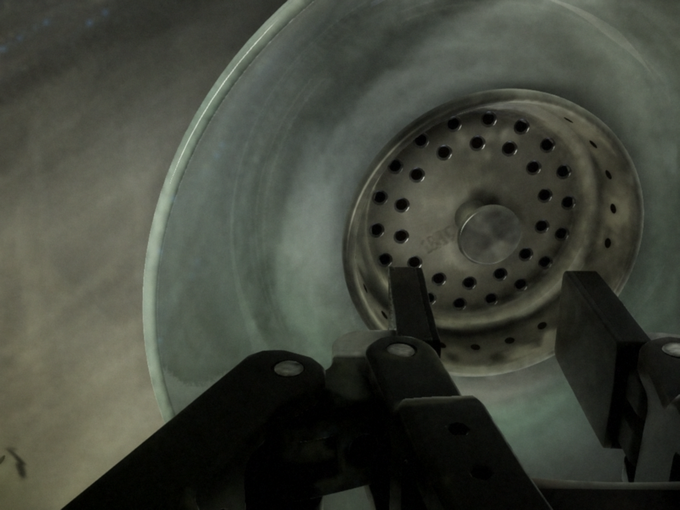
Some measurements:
What's the hand-relative offset to the spot at 29,414? In m, please. Number only. Positive means right and up and forward.
(-0.130, -0.059, +0.051)
What's the hand-relative offset to the spot at 275,325? In m, please. Number only. Positive means right and up and forward.
(-0.053, -0.029, +0.053)
What's the hand-relative offset to the spot at 544,51? In m, please. Number only. Use signs: + is right and up and forward.
(+0.023, +0.050, +0.063)
